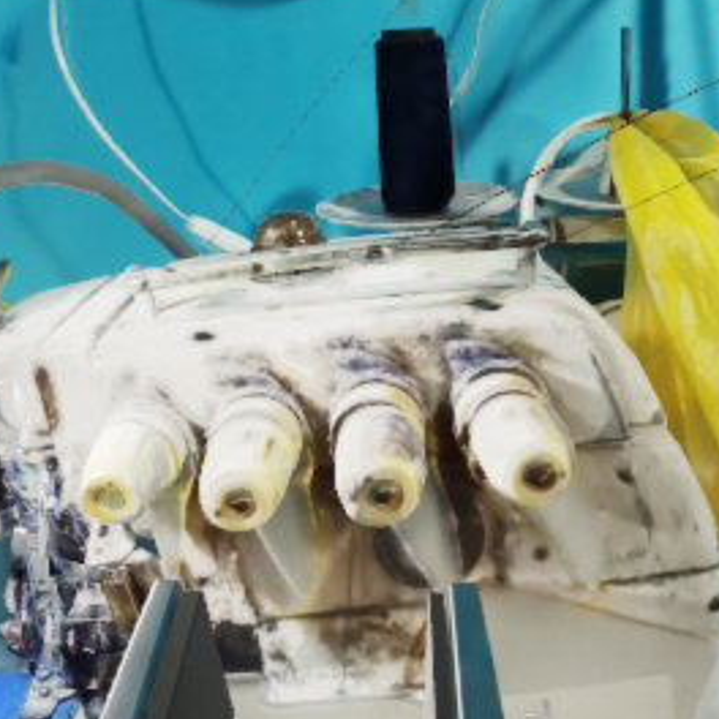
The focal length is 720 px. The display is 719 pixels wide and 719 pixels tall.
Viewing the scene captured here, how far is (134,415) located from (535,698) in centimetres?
15.0

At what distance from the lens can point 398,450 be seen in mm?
137

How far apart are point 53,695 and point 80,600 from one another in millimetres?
33

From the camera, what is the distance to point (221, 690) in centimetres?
9.7

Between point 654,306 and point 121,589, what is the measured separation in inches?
11.51

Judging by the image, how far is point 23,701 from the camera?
0.630 ft

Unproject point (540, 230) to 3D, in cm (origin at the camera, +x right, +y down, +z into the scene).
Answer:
(4.2, -3.2, 16.7)

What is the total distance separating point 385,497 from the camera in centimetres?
14.1

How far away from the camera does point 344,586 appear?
0.618ft

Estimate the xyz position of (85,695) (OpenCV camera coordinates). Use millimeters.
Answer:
(-87, 100, 196)

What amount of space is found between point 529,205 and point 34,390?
11.75 inches

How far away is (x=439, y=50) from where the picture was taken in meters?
0.382

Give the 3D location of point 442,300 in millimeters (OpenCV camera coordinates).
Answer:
(21, -15, 182)

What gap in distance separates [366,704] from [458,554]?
6.3 centimetres

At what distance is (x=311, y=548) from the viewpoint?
0.603 ft

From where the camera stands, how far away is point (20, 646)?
197mm

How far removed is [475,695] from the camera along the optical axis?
0.239 feet
